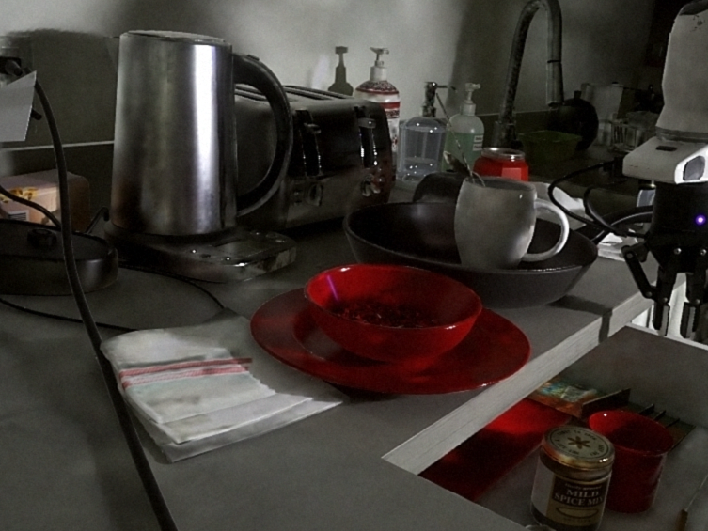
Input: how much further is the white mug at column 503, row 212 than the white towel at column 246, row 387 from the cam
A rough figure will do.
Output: About 30 cm.
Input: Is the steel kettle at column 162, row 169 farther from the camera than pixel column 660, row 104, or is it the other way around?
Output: Pixel column 660, row 104.
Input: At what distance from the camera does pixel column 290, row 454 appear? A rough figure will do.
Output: About 54 cm.
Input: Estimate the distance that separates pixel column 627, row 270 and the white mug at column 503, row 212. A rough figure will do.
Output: About 25 cm.
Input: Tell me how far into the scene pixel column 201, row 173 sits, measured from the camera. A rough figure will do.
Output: About 91 cm.
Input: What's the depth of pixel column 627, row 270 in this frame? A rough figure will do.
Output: About 105 cm.
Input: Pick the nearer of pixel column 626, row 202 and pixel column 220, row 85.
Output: Pixel column 220, row 85.
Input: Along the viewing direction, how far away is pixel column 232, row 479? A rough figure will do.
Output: About 50 cm.
